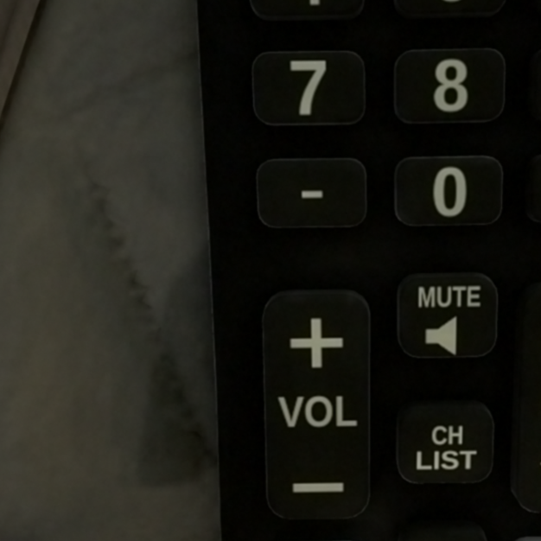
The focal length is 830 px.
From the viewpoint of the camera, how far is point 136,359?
10.1cm

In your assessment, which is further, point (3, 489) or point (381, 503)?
point (3, 489)

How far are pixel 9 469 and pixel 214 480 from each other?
0.025 metres

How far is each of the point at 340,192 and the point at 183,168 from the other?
0.031m

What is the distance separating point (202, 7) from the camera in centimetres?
7.2

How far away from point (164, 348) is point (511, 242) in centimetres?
4.6

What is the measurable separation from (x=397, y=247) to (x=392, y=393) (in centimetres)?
1.4

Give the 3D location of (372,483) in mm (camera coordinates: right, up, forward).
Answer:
(10, -20, 77)

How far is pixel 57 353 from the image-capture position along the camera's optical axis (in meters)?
0.101

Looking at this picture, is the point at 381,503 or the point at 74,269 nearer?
the point at 381,503

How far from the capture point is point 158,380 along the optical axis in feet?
0.333

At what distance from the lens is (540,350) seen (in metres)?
0.071

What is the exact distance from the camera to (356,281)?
74 millimetres

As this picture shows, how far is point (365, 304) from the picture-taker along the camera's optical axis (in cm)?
7.3

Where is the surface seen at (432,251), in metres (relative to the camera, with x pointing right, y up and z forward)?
(0.015, 0.002, 0.074)

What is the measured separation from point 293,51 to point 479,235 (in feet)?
0.075

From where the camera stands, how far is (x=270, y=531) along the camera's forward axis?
78 millimetres

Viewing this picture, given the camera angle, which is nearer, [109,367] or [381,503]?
[381,503]

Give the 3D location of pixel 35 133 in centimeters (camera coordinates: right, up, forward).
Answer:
(-2.7, 1.6, 10.0)

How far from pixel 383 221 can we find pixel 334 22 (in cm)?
1.7

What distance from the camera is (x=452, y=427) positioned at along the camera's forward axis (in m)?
0.073
